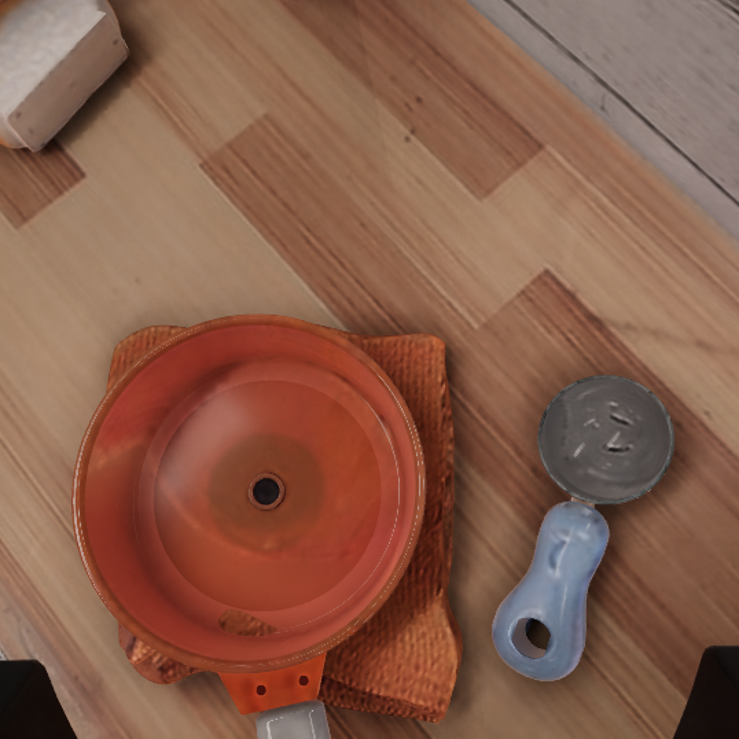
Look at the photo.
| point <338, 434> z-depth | 0.206 metres. |
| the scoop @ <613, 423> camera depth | 0.208 metres. |
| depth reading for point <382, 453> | 0.204 metres. |
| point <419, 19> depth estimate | 0.252 metres. |
